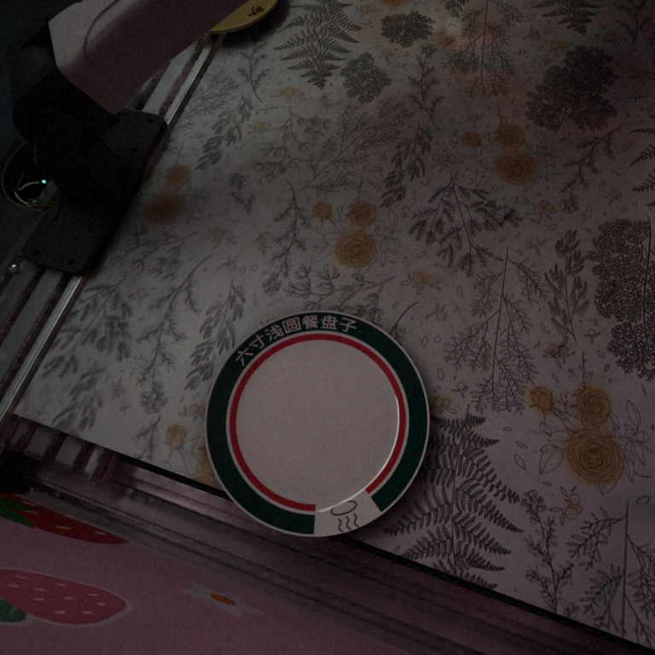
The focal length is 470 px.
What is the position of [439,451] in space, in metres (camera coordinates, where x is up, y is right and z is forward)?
(-0.100, 0.090, 0.380)

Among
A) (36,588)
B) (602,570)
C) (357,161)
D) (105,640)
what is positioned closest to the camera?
(105,640)

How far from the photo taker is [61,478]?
44.7 centimetres

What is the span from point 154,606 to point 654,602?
334 mm

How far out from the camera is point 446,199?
18.38 inches

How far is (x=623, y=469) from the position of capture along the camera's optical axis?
36.5 cm

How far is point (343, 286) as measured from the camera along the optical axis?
440 millimetres

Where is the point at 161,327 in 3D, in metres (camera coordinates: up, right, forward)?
(0.000, -0.154, 0.440)

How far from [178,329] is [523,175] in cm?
36.7

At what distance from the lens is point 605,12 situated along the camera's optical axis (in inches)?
21.36

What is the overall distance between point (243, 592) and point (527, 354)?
0.990 feet

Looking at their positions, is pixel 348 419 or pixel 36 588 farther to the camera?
pixel 348 419

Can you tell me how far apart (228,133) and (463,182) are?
0.259 meters

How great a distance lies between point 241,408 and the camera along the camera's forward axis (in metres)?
0.400

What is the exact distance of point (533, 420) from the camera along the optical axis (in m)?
0.383

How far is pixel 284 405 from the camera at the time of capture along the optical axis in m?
0.399

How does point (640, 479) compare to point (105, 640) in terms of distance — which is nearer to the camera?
point (105, 640)

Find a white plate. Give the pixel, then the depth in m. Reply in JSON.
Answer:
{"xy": [324, 429], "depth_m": 0.389}
